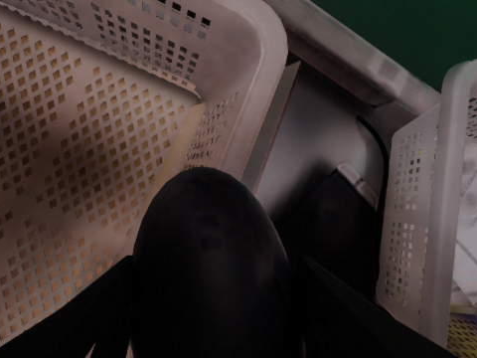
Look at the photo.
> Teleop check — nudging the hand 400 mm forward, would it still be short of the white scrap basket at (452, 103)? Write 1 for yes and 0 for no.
0
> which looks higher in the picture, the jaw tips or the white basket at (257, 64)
The white basket at (257, 64).
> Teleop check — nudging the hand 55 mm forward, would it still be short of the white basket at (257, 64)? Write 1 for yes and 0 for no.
1
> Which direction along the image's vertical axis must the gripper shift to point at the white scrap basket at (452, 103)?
Up.
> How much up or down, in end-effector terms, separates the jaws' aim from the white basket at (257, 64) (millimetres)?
59 mm up.
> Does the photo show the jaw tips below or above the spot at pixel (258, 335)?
Above.
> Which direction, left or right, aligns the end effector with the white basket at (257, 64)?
Right.
